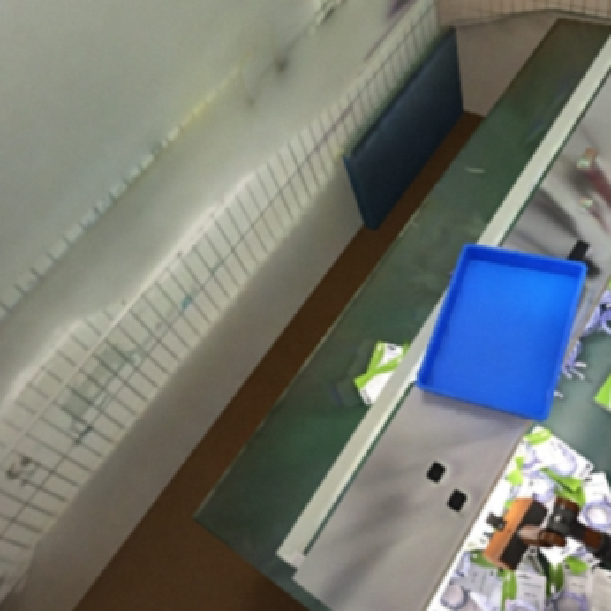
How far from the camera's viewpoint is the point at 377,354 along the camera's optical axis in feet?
7.143

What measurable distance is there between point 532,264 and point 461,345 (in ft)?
0.906

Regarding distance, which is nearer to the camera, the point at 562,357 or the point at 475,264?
the point at 562,357

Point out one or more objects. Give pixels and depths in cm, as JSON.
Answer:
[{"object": "packaged charging cable", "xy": [578, 585], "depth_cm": 170.0}, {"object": "blue tray", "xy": [509, 324], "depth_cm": 165.4}]

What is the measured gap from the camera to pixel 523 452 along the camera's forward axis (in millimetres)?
1842

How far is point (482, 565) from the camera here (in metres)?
1.734

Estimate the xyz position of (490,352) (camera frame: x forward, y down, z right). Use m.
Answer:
(1.630, 0.113, 0.449)

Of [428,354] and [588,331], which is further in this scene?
[588,331]

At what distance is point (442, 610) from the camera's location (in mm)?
1752

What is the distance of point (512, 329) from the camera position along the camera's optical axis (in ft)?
5.394

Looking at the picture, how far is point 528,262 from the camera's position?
169.6cm

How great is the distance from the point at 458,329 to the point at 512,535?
1.625 ft

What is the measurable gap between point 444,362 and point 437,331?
8.0 cm

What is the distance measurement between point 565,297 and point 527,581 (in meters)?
0.713

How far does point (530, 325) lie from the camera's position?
5.369ft

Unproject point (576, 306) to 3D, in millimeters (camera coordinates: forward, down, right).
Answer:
(1581, 2, 637)

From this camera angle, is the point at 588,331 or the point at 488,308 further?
the point at 588,331

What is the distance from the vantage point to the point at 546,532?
1.351m
